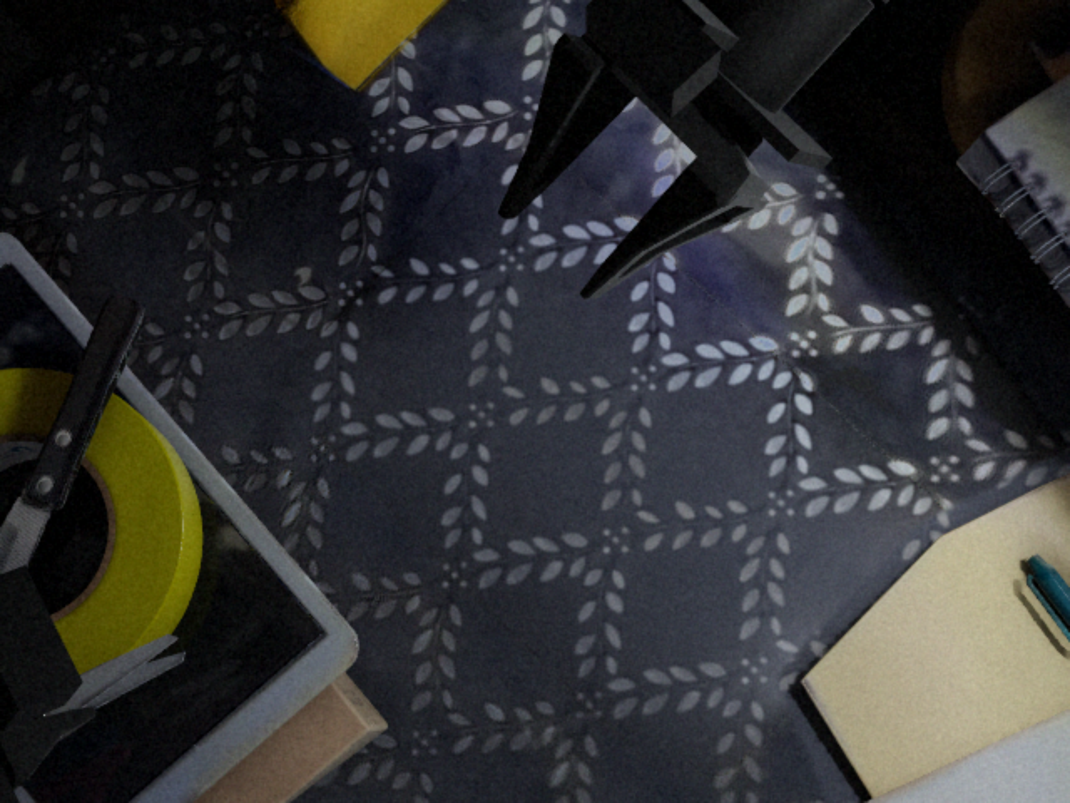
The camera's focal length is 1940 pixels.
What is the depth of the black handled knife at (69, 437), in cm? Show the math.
Real size ≈ 1.7 cm
Edges: (50, 428), (88, 446)
Apparent size = √((88 − 50)² + (446 − 428)²) = 42 px
Depth = focal length × real size / apparent size = 1940 × 1.7 / 42 = 78.5 cm
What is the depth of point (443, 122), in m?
0.92
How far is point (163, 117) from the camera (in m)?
0.92
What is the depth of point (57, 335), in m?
0.86
